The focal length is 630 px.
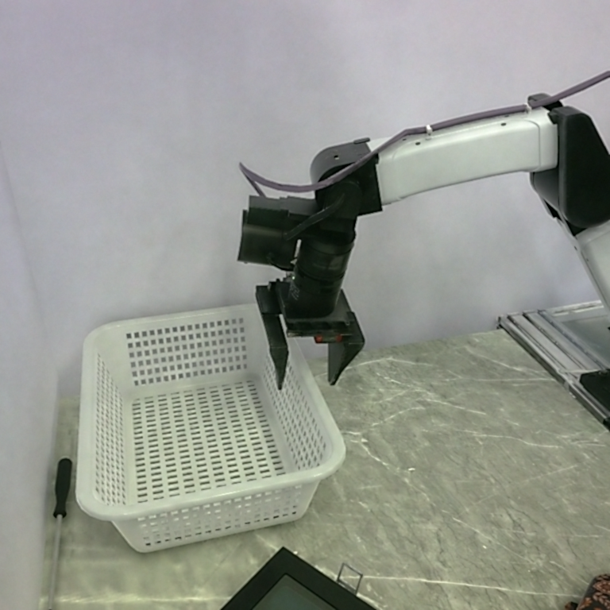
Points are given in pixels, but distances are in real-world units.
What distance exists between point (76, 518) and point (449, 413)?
489 millimetres

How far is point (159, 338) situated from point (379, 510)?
40.5cm

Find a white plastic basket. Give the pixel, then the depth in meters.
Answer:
[243, 499], 0.630 meters

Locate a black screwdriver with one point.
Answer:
(63, 492)

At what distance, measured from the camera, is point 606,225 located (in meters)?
0.661

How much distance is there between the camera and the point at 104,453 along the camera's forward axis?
2.272ft

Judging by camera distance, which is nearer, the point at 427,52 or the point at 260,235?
the point at 260,235

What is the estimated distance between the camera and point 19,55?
2.286 ft

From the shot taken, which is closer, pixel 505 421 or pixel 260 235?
pixel 260 235

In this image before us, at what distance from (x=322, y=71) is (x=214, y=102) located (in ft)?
0.476

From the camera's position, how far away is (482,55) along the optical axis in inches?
33.83

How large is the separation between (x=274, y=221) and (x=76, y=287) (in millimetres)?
343

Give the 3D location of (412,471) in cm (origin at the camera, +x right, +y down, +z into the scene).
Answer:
(13.2, 20.3, 76.9)

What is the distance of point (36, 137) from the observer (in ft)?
2.433

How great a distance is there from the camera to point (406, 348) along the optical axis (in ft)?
3.292

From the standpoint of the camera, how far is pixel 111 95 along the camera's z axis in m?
0.744

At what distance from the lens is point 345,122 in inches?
33.33

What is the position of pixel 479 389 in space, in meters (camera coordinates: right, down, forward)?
(0.252, 0.122, 0.910)

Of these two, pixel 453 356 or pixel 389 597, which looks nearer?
pixel 389 597
